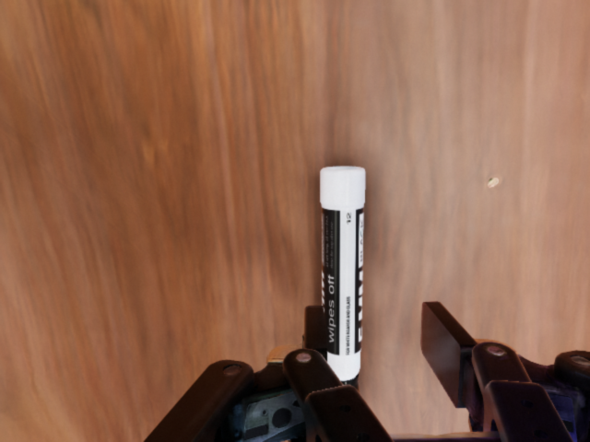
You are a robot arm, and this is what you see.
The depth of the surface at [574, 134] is 174 mm.
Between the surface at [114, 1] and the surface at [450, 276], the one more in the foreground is the surface at [114, 1].
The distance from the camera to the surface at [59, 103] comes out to 168 mm.
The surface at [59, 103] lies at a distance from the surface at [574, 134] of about 214 mm.
